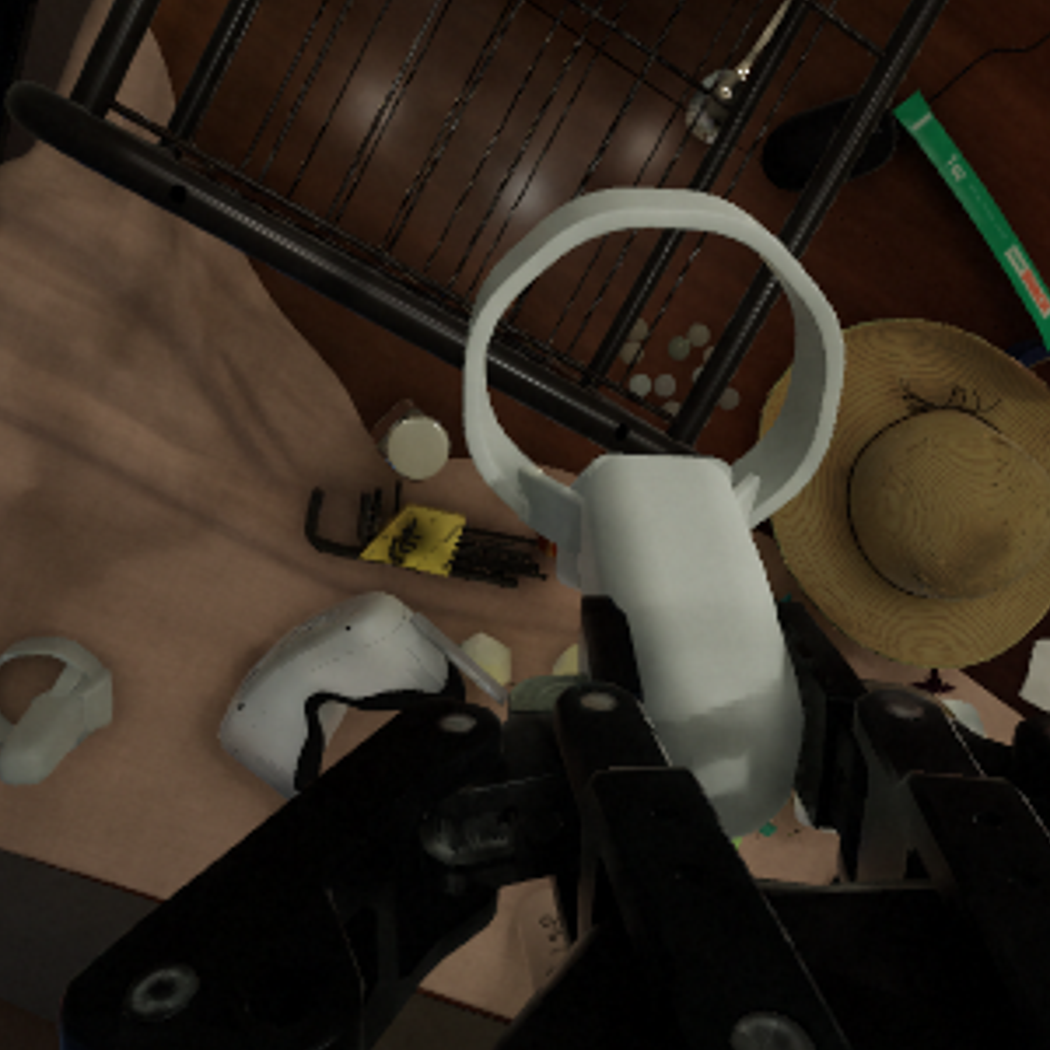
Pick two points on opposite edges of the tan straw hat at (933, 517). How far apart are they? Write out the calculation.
Real span ~ 26.9 cm
Edges: (882, 656), (997, 350)
Apparent span = sqrt((997 - 882)**2 + (656 - 350)**2) = 327 px
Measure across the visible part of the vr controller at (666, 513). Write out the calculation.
Real span ~ 8.0 cm
Edges: (560, 584), (839, 399)
Apparent span = sqrt((839 - 560)**2 + (584 - 399)**2) = 335 px
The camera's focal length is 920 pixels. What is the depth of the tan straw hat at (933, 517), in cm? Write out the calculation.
Distance from the camera = focal length * real span / apparent span = 920 * 26.9 / 327 = 75.7 cm
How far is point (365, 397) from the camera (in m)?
0.721
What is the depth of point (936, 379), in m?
0.751
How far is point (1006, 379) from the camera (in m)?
0.754
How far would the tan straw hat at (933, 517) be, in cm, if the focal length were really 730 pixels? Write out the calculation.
Distance from the camera = focal length * real span / apparent span = 730 * 26.9 / 327 = 60.1 cm
